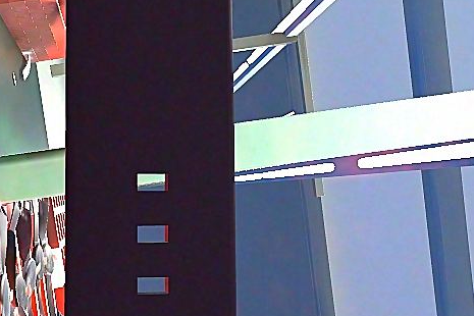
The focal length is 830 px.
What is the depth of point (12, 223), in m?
0.86
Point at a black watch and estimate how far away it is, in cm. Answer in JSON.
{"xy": [151, 27], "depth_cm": 10.1}
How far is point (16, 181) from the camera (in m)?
0.83
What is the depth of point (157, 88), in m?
0.10
